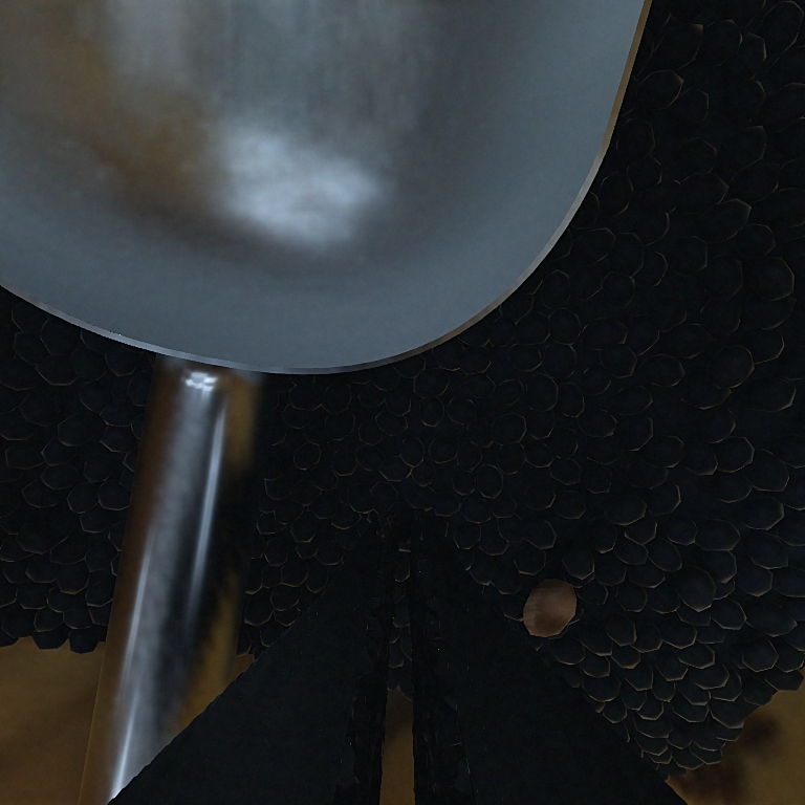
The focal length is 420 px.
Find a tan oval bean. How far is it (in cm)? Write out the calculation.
Position in the image: (542, 608)
Edge pixels: (523, 607), (575, 607)
Span in the image = 575 - 523 = 52 px
True span ≈ 1.3 cm
Depth = focal length · true span / span in the image = 420 · 1.3 / 52 = 10.5 cm
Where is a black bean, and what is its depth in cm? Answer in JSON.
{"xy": [775, 279], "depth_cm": 8.4}
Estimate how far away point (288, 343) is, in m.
0.08
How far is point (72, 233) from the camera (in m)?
0.07
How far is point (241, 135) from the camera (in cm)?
8.9
